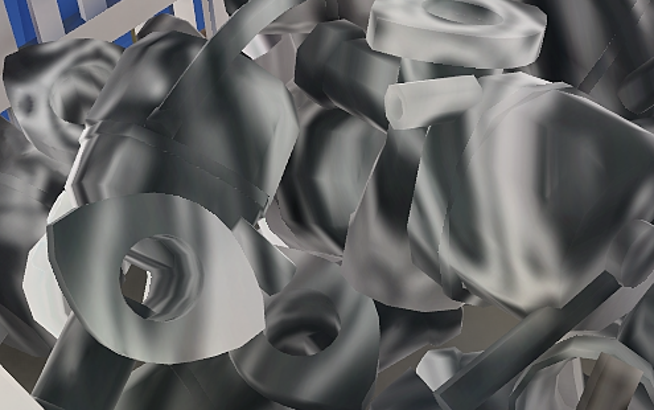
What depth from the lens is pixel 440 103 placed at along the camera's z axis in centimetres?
26.1

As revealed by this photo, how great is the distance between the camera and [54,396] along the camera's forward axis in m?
0.283

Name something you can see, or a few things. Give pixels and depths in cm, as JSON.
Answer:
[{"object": "dark grey metal component", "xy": [208, 168], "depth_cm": 28.8}]

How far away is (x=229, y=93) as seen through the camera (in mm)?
292

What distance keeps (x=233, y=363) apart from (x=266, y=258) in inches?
1.13

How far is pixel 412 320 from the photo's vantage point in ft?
1.066

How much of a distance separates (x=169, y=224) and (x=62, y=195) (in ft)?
0.171

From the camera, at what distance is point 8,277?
0.330m

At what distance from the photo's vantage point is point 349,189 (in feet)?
1.044

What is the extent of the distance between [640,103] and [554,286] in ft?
0.225

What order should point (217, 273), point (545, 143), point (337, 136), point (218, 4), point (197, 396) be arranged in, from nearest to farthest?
1. point (545, 143)
2. point (217, 273)
3. point (197, 396)
4. point (337, 136)
5. point (218, 4)

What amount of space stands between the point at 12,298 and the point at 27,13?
0.348ft

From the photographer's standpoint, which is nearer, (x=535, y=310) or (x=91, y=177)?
(x=535, y=310)

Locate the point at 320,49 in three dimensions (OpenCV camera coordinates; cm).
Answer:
(-0.2, -3.8, 31.0)

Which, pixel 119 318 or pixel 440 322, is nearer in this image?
pixel 119 318

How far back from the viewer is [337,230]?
324 millimetres

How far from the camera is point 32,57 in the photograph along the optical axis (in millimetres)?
349

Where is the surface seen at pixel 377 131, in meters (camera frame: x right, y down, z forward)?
(0.013, -0.019, 0.319)
